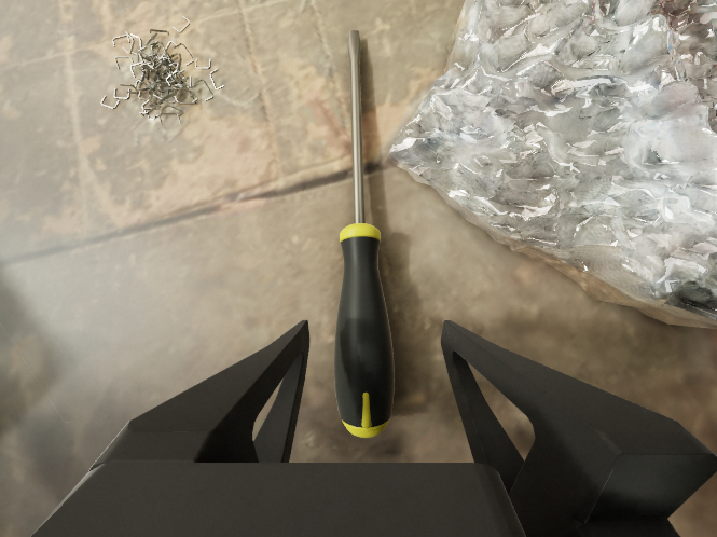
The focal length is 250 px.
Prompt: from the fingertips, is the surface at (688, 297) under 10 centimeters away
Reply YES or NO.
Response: NO

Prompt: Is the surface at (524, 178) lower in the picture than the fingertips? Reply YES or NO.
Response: NO.

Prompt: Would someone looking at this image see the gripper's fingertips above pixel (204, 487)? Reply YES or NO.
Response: YES.

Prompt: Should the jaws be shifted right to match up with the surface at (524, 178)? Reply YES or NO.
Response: YES

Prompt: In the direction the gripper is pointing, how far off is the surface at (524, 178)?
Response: Around 6.4 centimeters to go.

